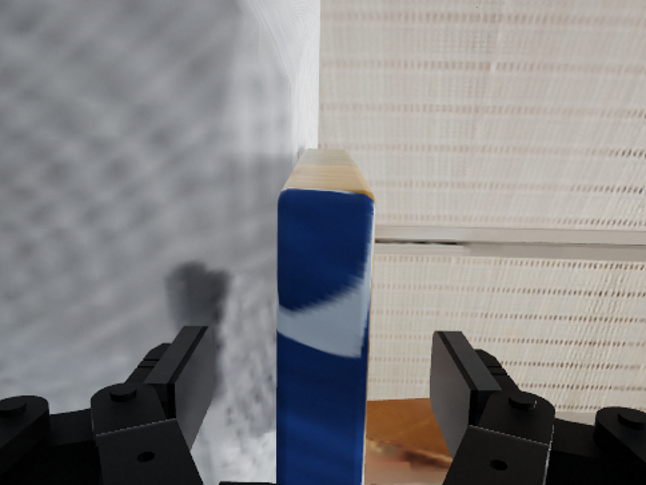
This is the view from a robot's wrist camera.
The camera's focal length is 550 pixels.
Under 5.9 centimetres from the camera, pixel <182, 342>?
no
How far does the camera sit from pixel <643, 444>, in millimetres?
93 millimetres
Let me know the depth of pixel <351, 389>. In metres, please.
0.130 metres
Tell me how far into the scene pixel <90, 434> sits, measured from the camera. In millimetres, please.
102 millimetres
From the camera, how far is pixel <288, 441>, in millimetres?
133 millimetres
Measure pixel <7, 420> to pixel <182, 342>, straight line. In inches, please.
1.7 inches
